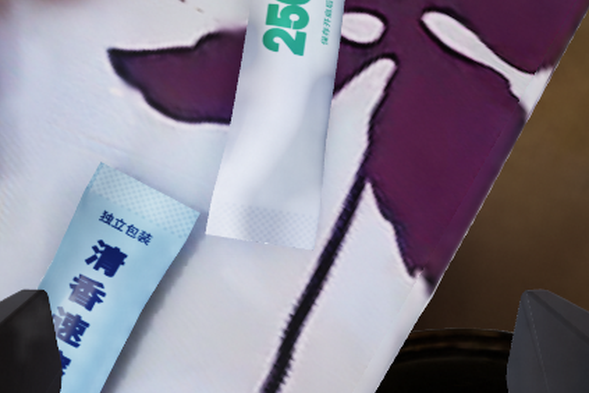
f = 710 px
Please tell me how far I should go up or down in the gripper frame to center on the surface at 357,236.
27 mm down
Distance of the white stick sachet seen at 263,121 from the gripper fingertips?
72 mm
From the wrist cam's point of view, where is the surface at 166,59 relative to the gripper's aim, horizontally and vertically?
26 mm left and 4 mm up
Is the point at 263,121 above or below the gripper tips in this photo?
above
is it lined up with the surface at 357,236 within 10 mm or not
no
